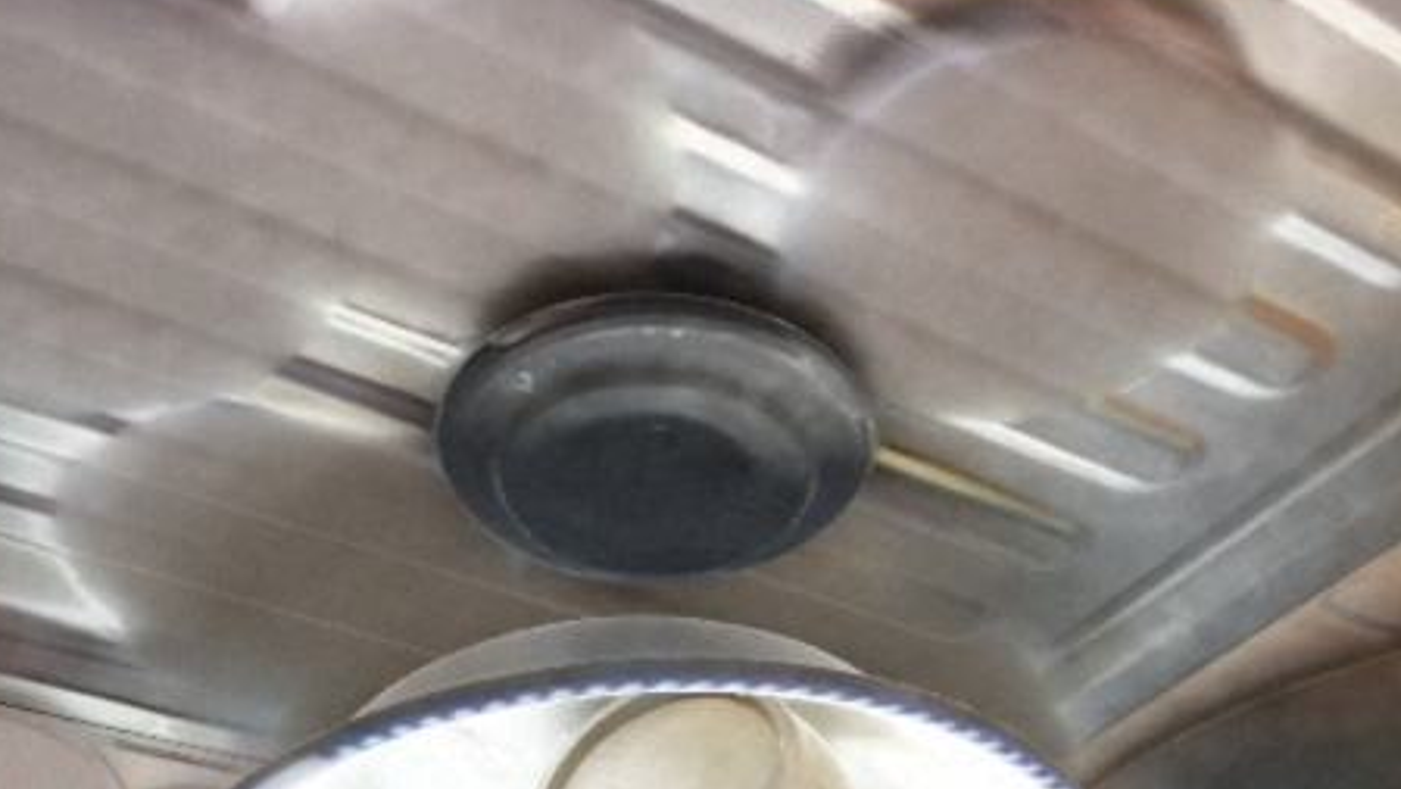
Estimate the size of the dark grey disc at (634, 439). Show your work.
Real span ≈ 8.7 cm
Opposite edges: (436, 439), (872, 439)
Span in pixels = 872 - 436 = 436 px
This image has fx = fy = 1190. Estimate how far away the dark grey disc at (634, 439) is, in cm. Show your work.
Distance = focal length · real span / span in pixels = 1190 · 8.7 / 436 = 23.7 cm
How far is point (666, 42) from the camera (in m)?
0.191
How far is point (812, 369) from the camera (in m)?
0.221
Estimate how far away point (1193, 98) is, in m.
0.196
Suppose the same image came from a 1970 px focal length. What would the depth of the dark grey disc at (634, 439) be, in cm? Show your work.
Distance = focal length · real span / span in pixels = 1970 · 8.7 / 436 = 39.3 cm
